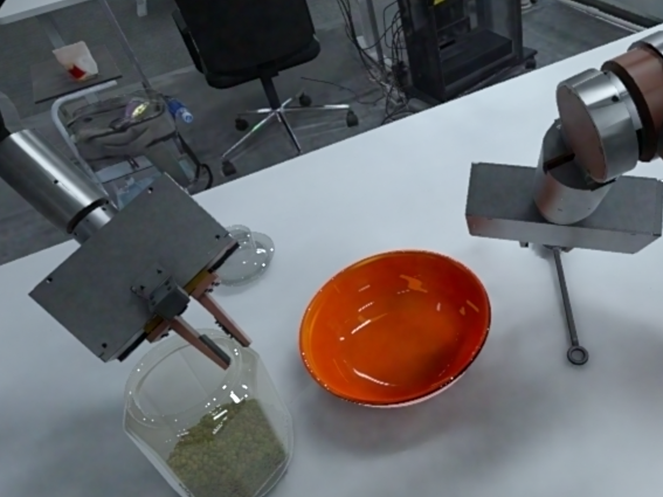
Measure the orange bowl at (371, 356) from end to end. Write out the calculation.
Actual size ≈ 20.0 cm
Edge pixels: (299, 328), (489, 328)
Apparent size = 489 - 299 = 190 px
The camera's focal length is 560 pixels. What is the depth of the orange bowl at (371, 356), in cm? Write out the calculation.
Distance = focal length · actual size / apparent size = 560 · 20.0 / 190 = 58.9 cm
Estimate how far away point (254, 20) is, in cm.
203.3
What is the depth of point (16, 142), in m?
0.460
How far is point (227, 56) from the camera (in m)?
2.077
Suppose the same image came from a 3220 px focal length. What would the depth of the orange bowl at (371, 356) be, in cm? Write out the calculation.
Distance = focal length · actual size / apparent size = 3220 · 20.0 / 190 = 338.9 cm
